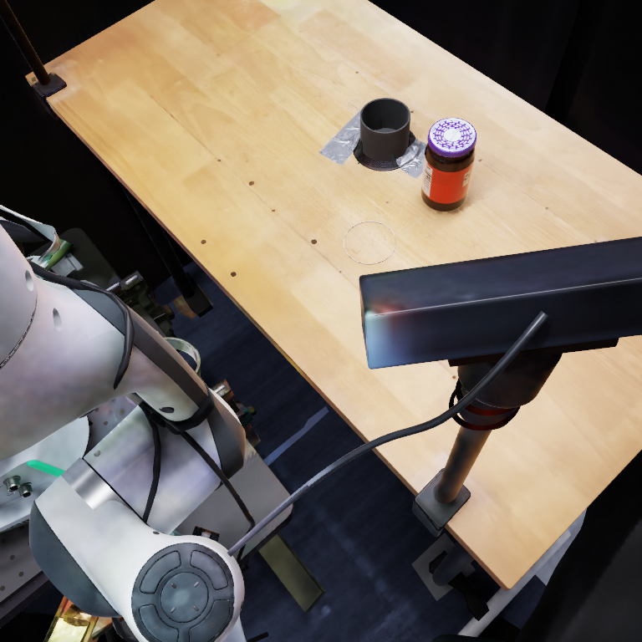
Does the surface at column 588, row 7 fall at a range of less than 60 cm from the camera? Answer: No.
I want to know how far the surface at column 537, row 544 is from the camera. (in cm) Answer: 72.2 cm.
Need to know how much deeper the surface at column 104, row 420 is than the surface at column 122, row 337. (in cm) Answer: 49.0 cm.
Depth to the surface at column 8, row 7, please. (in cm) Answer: 102.1 cm.
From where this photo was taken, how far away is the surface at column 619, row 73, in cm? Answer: 120.0 cm.
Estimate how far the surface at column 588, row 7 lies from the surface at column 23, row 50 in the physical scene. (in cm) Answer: 107.2 cm.
